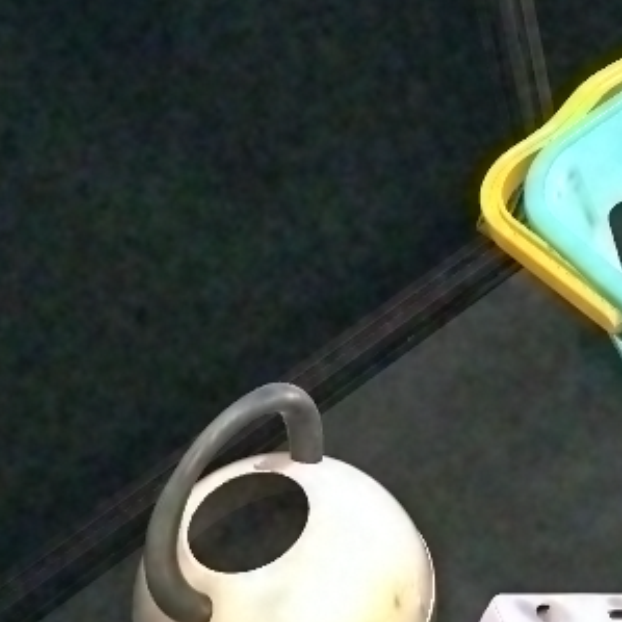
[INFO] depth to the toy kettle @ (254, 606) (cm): 57.8
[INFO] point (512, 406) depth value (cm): 70.2
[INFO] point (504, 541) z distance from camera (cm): 64.8
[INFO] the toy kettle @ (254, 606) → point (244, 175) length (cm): 19.4
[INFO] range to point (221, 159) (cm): 65.5
